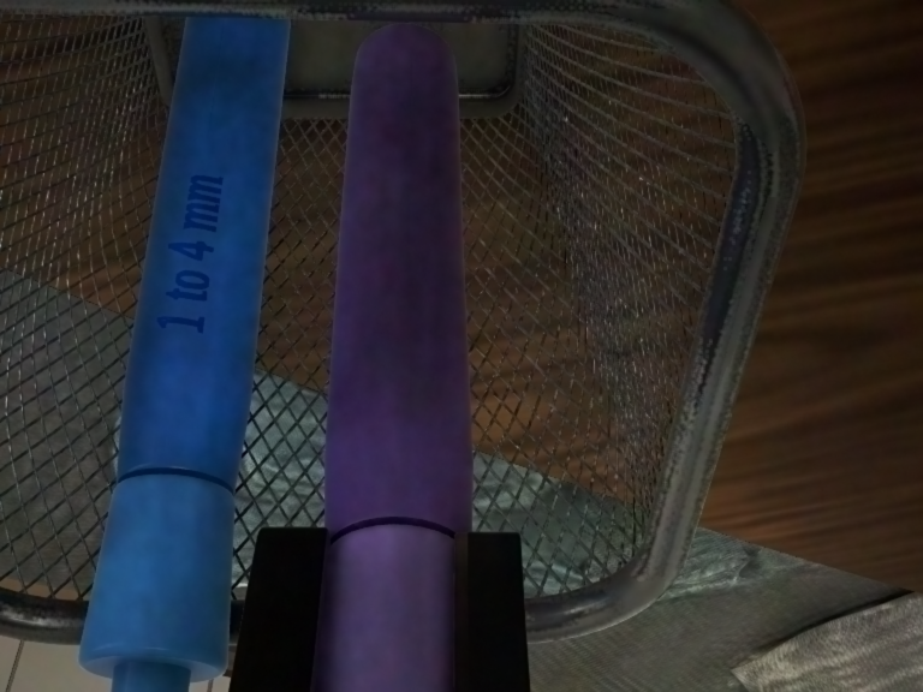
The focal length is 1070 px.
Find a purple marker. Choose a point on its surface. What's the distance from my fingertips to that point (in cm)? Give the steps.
Where the fingertips would meet: pixel (394, 587), depth ≈ 11.6 cm
Purple marker: pixel (410, 336), depth ≈ 12.4 cm
Forward = object depth - fingertip depth = 12.4 - 11.6 = 0.8 cm
Right of the fingertips ≈ 0.1 cm
Down from the fingertips ≈ -2.7 cm
Distance = √(forward² + right² + down²) = √(0.8² + 0.1² + (-2.7)²) = 2.8 cm
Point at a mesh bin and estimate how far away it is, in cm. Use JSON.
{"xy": [760, 157], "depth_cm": 8.7}
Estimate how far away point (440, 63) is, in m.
0.16
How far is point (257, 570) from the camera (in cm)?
10.4
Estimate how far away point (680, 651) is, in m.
1.26
